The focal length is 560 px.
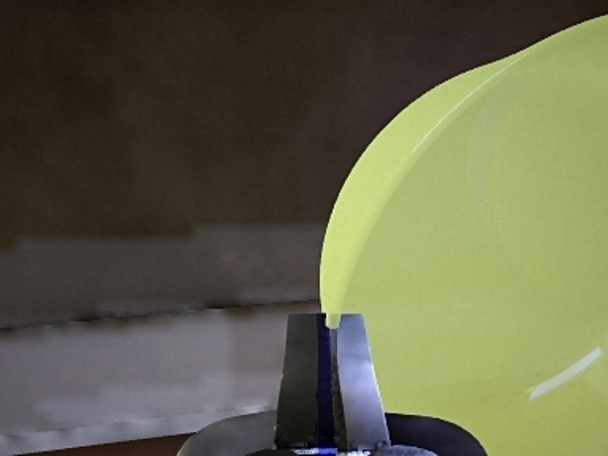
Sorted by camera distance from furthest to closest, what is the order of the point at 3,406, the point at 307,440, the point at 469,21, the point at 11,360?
the point at 469,21 → the point at 11,360 → the point at 3,406 → the point at 307,440

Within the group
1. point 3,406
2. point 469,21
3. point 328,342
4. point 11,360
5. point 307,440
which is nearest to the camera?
point 307,440

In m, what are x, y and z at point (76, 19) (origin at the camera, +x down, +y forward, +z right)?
(-0.089, 0.240, -0.097)

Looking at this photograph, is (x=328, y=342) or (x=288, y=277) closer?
(x=328, y=342)

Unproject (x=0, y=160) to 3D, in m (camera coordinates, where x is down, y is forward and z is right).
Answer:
(-0.030, 0.251, -0.135)

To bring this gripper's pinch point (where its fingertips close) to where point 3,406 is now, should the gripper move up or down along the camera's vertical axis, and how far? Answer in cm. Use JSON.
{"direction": "down", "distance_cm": 4.2}

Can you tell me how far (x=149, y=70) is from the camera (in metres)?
0.250

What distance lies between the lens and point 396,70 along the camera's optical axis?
26.8 centimetres

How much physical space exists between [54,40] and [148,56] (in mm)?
39

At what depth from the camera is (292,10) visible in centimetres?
25.3

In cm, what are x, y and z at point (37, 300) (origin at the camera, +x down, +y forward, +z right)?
(3.5, 27.1, -12.8)

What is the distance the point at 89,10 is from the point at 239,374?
0.545ft

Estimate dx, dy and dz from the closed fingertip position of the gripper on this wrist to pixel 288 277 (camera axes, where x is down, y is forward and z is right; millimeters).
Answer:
(1, 187, -12)

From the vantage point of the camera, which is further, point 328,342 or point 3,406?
point 3,406

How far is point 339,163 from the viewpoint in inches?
10.89

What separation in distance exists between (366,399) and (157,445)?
6.02 inches

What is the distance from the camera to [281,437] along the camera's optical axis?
6.6cm

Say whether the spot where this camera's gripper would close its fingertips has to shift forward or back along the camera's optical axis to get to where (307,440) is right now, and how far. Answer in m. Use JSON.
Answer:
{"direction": "back", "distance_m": 0.037}

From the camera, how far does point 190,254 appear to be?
0.277m

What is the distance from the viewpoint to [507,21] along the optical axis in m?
0.270

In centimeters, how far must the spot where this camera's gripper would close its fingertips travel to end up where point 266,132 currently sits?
18.0

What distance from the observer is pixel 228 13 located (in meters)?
0.249

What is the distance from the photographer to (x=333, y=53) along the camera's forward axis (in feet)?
0.857

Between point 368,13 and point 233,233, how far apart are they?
122mm

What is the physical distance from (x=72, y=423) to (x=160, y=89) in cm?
14.3

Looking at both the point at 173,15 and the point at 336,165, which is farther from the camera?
the point at 336,165
